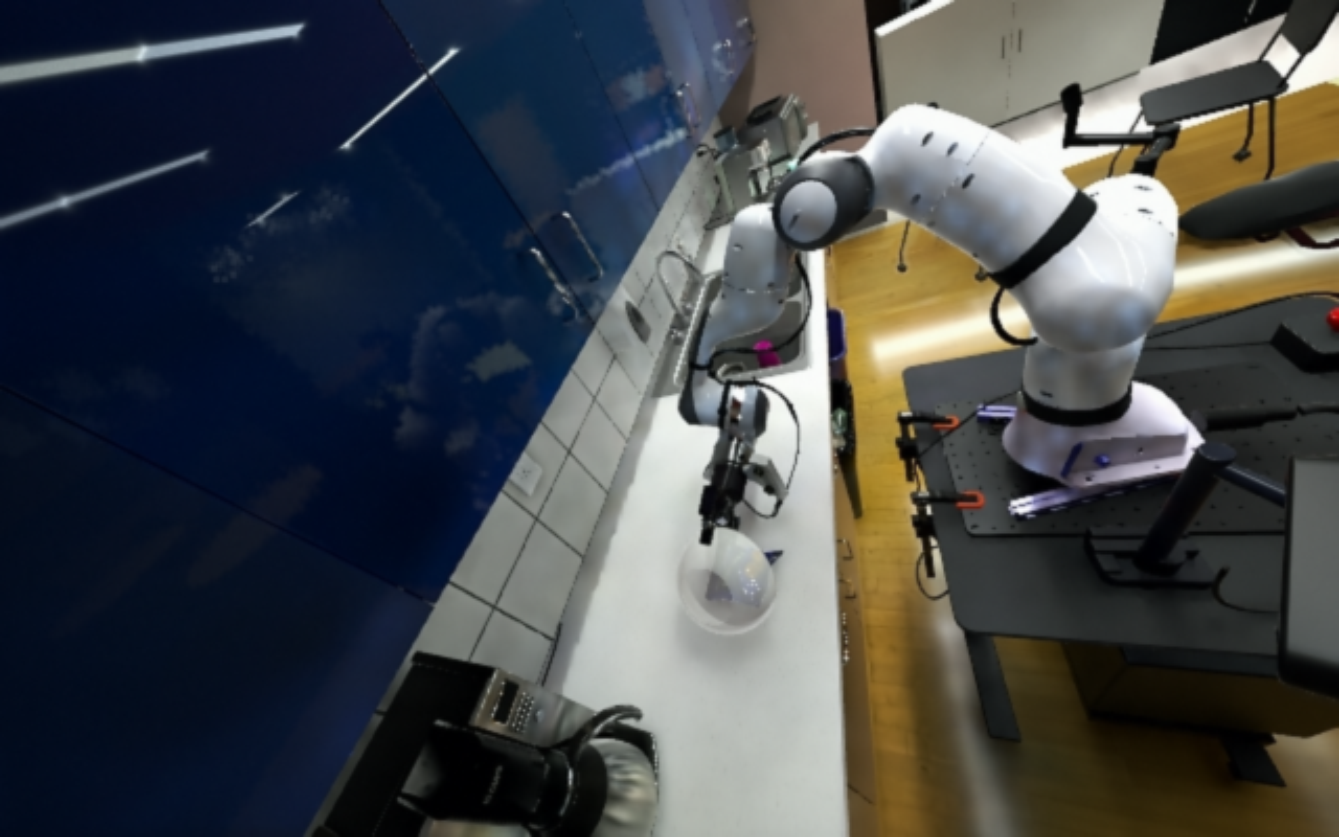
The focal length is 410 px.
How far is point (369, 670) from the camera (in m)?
0.325
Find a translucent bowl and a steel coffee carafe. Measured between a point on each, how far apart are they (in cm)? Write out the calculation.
Translucent bowl: at (729, 586), depth ≈ 70.8 cm
Steel coffee carafe: at (620, 810), depth ≈ 59.3 cm
Offset across the image ≈ 32.5 cm
Depth offset = 70.8 - 59.3 = 11.5 cm
Distance = √(offset across the image² + depth offset²) = √(32.5² + 11.5²) = 34.5 cm
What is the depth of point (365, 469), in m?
0.342
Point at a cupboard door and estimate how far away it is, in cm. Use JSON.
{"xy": [578, 145], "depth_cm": 68.4}
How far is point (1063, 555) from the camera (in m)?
0.625
